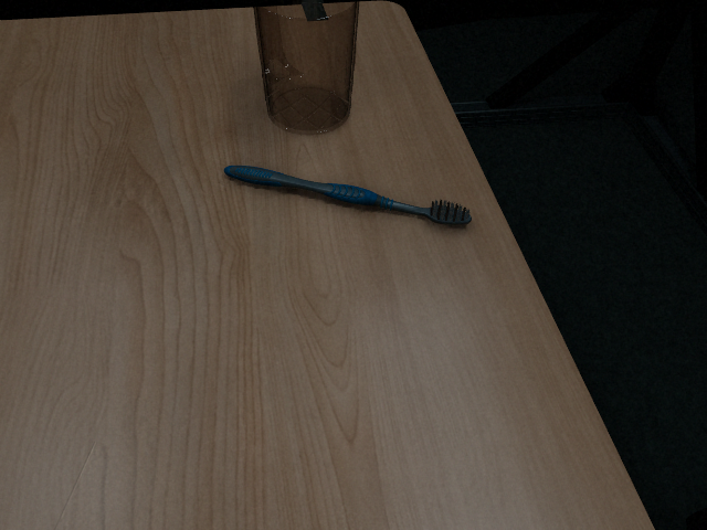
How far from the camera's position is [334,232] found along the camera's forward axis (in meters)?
0.407

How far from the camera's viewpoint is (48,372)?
33.0 centimetres

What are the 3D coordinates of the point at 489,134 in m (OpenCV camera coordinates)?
(0.356, -0.342, 1.531)

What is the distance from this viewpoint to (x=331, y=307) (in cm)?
36.6

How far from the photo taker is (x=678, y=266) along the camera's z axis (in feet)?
4.116

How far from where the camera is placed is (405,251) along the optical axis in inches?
15.69

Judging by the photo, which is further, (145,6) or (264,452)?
(145,6)

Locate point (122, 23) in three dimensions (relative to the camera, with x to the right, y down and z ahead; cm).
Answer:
(-22.6, -23.6, 57.2)

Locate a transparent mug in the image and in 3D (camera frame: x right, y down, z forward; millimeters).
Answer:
(293, 88), at (-45, -132, 438)

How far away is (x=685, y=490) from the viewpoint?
94.3 centimetres

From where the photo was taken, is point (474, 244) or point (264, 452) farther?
point (474, 244)

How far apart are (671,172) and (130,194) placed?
137.2 cm

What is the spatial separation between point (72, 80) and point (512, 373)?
43.8 centimetres

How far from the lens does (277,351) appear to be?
0.345 metres

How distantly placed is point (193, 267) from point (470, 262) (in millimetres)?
183

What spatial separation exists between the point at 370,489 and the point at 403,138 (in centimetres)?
28.3

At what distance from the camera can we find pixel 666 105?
164.5 centimetres

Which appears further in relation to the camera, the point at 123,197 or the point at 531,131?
the point at 531,131
